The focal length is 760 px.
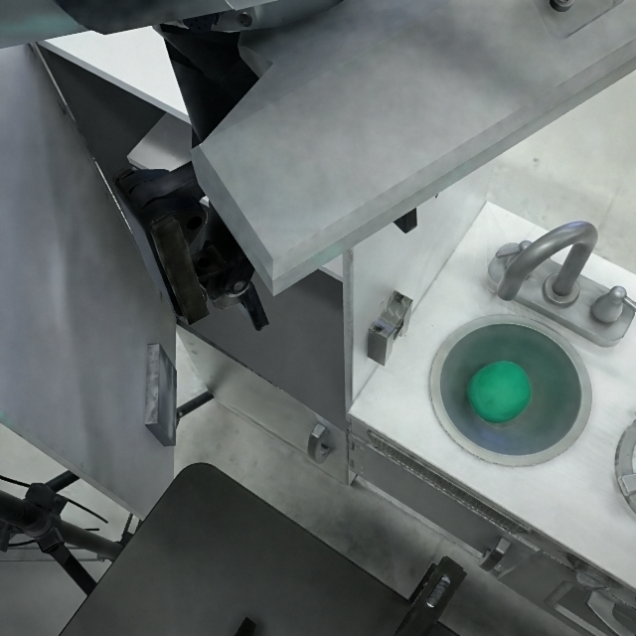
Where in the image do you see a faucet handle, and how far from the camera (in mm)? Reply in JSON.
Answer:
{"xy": [601, 312], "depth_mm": 772}

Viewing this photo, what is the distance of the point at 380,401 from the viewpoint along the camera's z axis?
2.561ft

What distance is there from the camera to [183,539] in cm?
48.4

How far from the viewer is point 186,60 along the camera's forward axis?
23.0 cm

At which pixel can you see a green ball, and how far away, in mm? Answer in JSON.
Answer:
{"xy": [498, 398], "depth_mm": 782}

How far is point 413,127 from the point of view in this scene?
175 mm

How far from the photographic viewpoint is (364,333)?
0.660m

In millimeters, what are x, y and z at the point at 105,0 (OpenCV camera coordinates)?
(-26, -39, 92)

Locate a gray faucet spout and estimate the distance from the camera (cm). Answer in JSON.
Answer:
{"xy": [529, 258], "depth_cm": 67.0}

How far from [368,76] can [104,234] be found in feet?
1.650

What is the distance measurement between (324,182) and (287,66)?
0.034m

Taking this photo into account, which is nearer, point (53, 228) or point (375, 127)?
point (375, 127)

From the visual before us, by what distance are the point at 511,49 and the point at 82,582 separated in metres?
0.788

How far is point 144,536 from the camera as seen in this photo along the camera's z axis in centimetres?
48.6

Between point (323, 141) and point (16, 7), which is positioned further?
point (323, 141)

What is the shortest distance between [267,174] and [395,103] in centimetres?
3.5

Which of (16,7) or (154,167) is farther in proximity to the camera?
(154,167)

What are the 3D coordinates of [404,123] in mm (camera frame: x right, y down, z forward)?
(20, -45, 175)

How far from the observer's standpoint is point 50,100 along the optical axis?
20.93 inches

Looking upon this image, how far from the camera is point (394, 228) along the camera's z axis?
0.560 m
